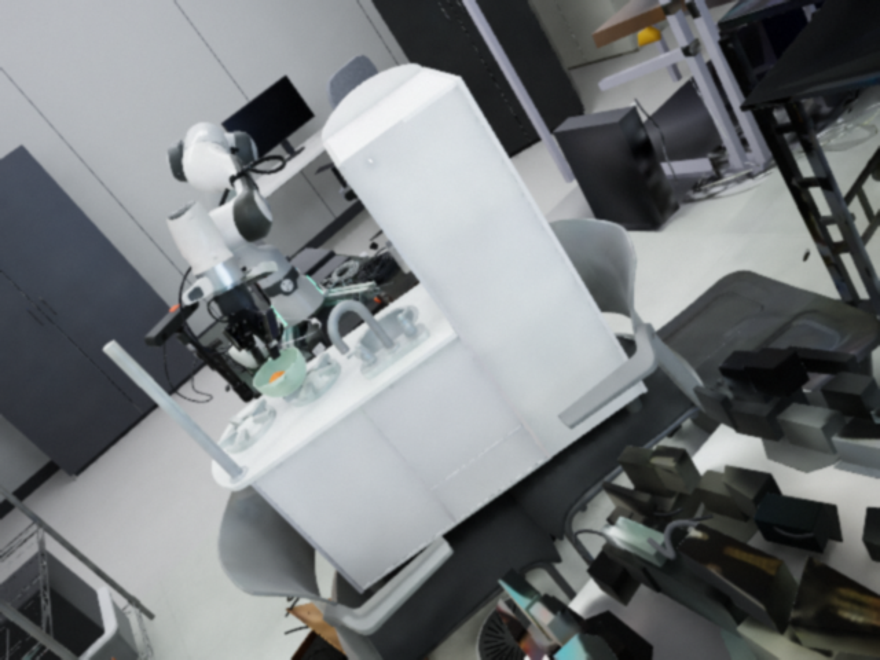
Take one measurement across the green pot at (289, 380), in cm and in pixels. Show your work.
Actual size ≈ 11.4 cm
Edge pixels: (262, 393), (302, 354)
Size in pixels = √((302 - 262)² + (393 - 354)²) = 56 px
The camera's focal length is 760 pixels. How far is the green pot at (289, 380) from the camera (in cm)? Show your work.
Depth = focal length · actual size / size in pixels = 760 · 11.4 / 56 = 154.7 cm
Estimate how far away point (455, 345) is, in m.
1.46
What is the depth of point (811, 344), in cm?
172.8
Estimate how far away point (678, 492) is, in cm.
109.5
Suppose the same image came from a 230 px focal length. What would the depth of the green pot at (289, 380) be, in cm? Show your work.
Depth = focal length · actual size / size in pixels = 230 · 11.4 / 56 = 46.8 cm
